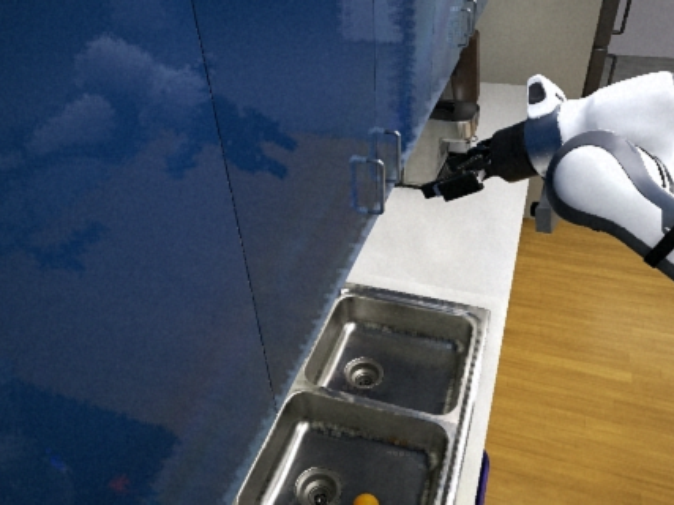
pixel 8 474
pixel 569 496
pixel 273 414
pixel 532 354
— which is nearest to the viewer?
pixel 8 474

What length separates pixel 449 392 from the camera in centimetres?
156.8

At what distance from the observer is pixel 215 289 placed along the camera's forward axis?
51.3cm

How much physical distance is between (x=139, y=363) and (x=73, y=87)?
0.205 meters

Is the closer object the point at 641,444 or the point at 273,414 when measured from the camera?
the point at 273,414

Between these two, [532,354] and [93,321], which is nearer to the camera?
[93,321]

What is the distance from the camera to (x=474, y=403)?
1389 millimetres

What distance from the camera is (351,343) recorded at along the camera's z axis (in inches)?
68.53

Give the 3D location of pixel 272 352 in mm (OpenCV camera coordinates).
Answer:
(-77, 119, 668)

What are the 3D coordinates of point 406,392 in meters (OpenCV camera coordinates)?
(0.196, 0.394, 1.586)

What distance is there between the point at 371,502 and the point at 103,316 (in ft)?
3.533

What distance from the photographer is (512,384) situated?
2.459 m

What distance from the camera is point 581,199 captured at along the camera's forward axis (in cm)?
56.7

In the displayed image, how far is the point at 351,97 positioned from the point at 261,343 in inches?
14.65

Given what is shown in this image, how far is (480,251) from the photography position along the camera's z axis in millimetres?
1857

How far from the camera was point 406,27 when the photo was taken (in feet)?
3.349

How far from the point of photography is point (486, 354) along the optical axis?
151.1 centimetres

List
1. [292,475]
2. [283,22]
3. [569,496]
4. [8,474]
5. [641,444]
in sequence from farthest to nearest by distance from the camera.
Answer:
[641,444], [569,496], [292,475], [283,22], [8,474]

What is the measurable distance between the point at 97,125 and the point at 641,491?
2.323 meters

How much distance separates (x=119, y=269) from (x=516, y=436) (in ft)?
7.186

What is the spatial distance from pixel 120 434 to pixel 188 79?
0.269 m

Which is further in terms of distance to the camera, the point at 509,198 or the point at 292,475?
the point at 509,198

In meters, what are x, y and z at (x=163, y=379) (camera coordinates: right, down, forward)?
(-0.141, 0.103, 0.457)
